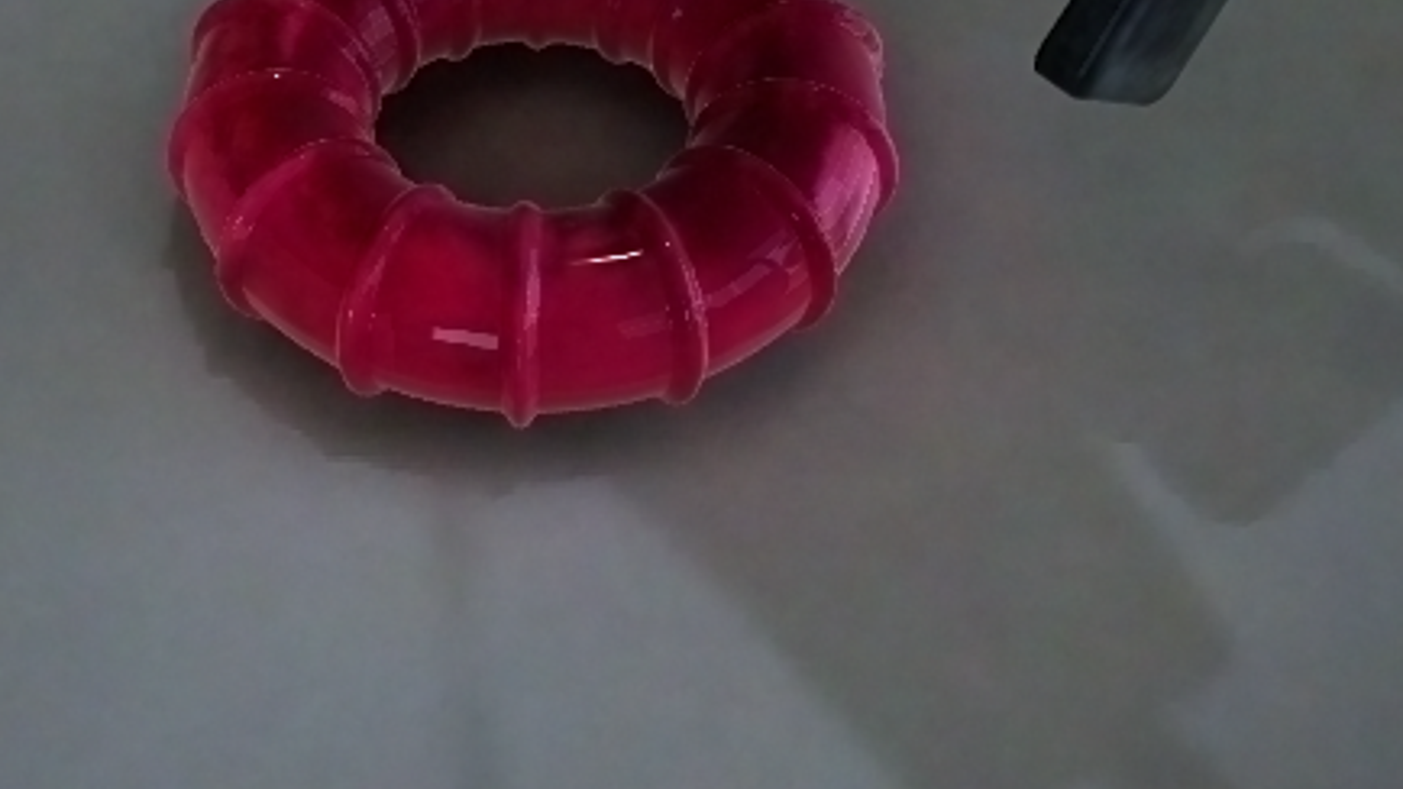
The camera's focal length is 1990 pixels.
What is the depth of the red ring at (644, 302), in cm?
25.5
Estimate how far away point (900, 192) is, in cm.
27.7
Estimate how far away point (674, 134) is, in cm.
28.5
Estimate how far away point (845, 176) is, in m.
0.246
